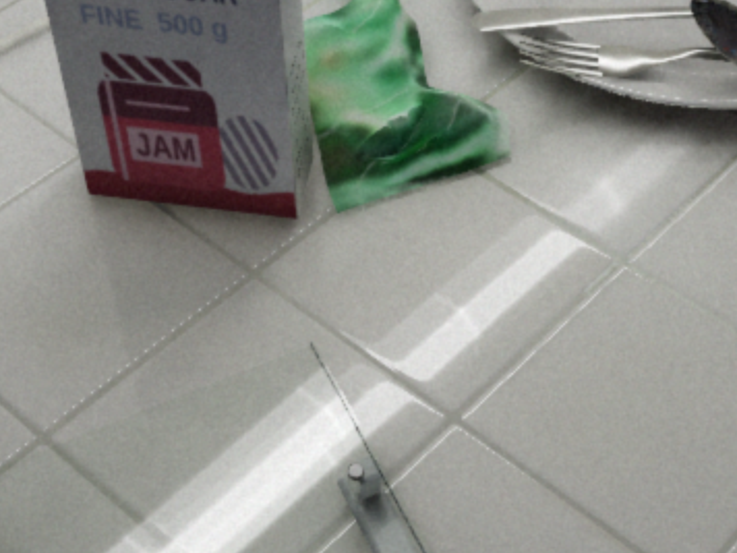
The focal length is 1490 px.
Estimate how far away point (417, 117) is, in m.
0.680
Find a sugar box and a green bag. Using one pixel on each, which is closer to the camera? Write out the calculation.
Sugar box: pixel (197, 85), depth ≈ 60.5 cm
Green bag: pixel (361, 59), depth ≈ 69.3 cm
Compare the depths: 60.5 < 69.3
Closer to the camera: sugar box
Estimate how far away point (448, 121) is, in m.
0.674
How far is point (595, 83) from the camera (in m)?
0.684
